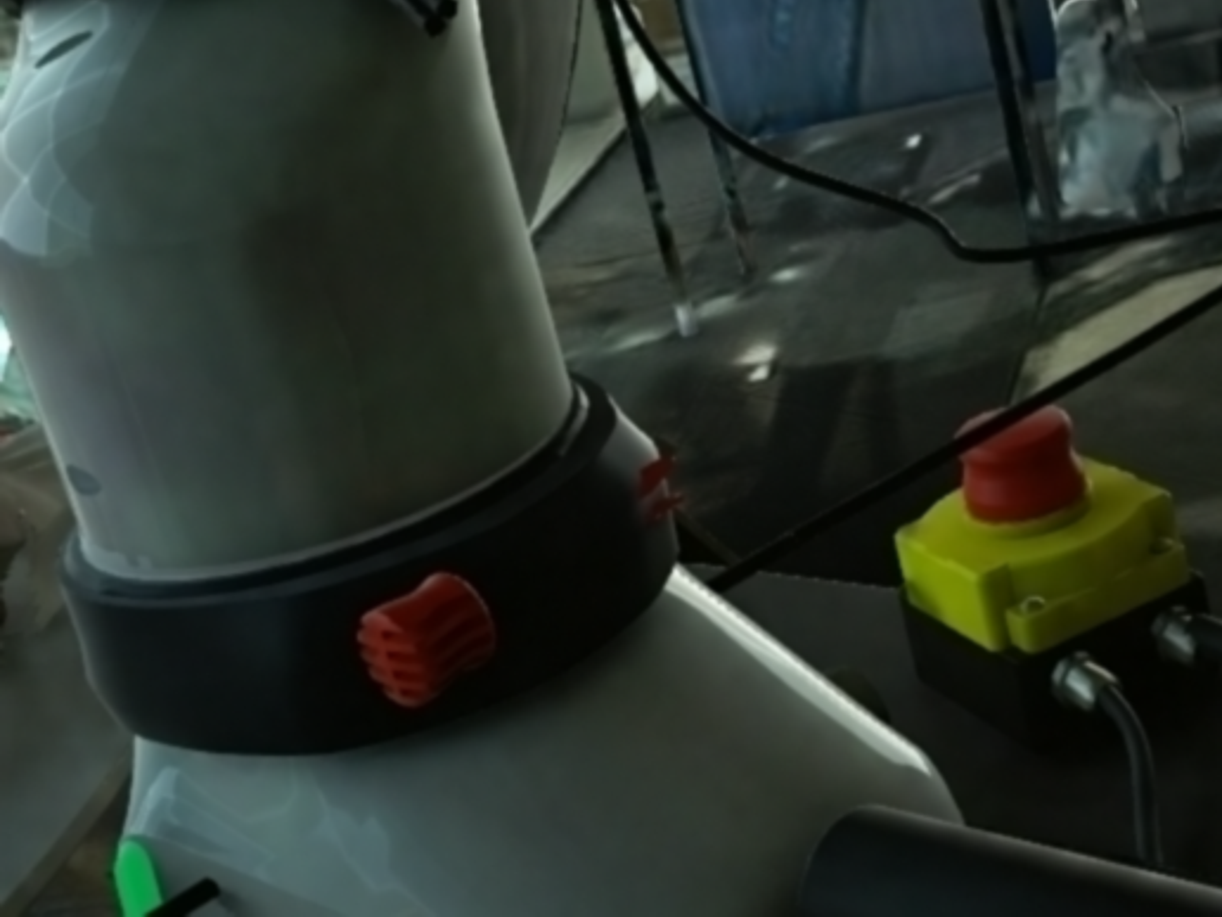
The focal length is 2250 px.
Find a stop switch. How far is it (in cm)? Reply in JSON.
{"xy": [1073, 586], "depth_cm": 67.0}
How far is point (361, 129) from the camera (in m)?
0.432
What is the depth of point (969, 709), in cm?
70.8
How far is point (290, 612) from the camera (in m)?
0.431
